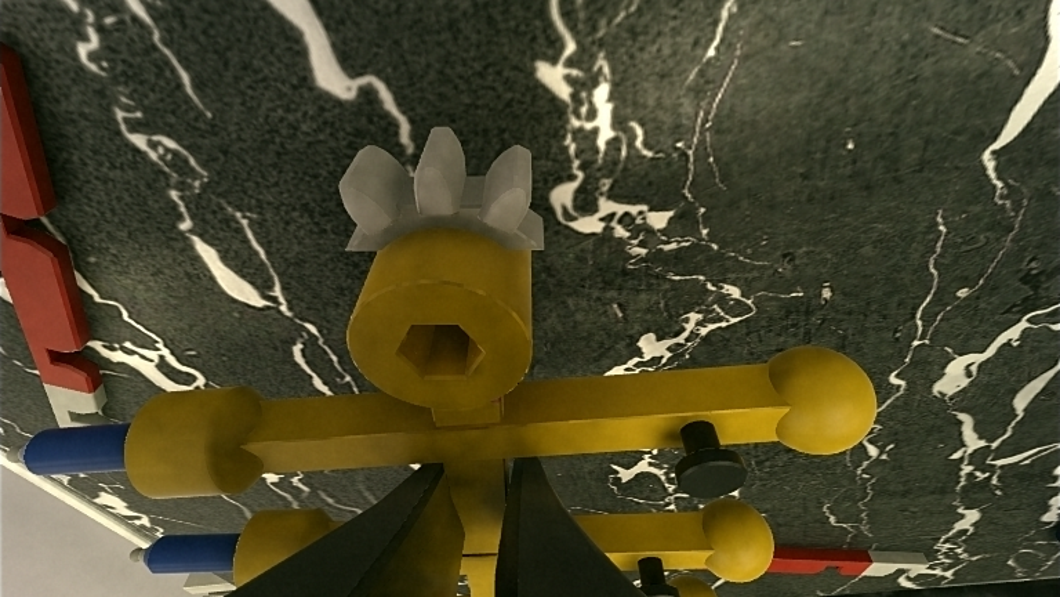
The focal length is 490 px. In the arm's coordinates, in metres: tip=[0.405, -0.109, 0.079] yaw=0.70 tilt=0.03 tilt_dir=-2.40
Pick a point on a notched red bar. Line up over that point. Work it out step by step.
Notched red bar: at (803, 558)
Going straight down, the gripper lands at: (498, 307)
Error right in the image ≈ 0.142 m
Error up in the image ≈ -0.151 m
Image right, in the arm's axes = (cos(yaw), sin(yaw)) = (cos(0.70), sin(0.70)) = (0.765, 0.644)
Image up, in the arm's axes = (-sin(yaw), cos(yaw)) = (-0.644, 0.765)
Move = error right × image right + error up × image up = 0.142 × (0.765, 0.644) + (-0.151) × (-0.644, 0.765) = (0.206, -0.024) m
Target = tip + move = (0.405, -0.109) + (0.206, -0.024) = (0.611, -0.133) m
Length of the move = √(0.206² + (-0.024)²) = 0.207 m
Already lined up (within 0.02 m)? 0.207 ≥ 0.02, so no
